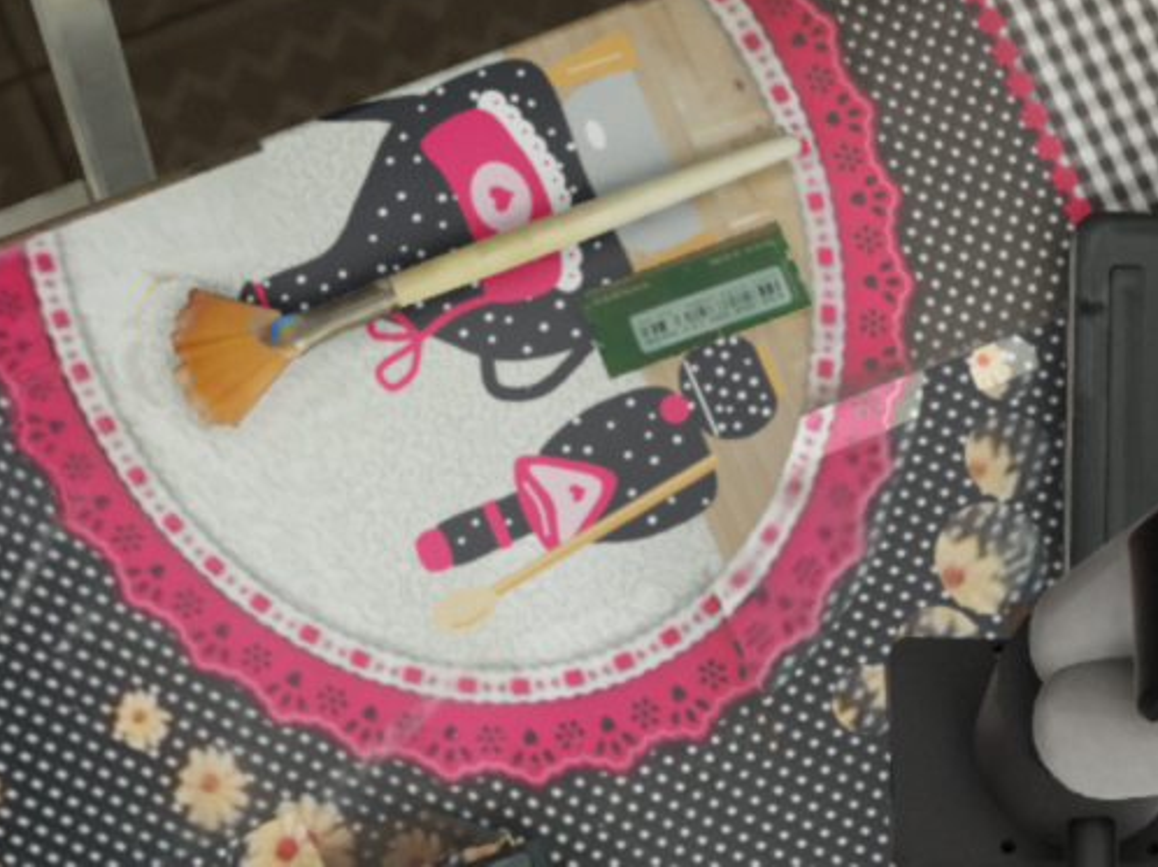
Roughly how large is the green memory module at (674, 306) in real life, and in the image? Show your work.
Real size ≈ 6.9 cm
Edges: (593, 337), (794, 262)
Apparent size = √((794 − 593)² + (337 − 262)²) = 215 px
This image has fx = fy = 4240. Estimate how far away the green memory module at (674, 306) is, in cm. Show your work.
Depth = focal length × real size / apparent size = 4240 × 6.9 / 215 = 136.1 cm
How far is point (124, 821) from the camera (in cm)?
131.0
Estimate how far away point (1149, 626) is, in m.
1.07
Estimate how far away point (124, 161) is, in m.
1.61
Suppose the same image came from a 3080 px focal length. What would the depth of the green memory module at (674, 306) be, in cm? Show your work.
Depth = focal length × real size / apparent size = 3080 × 6.9 / 215 = 98.8 cm
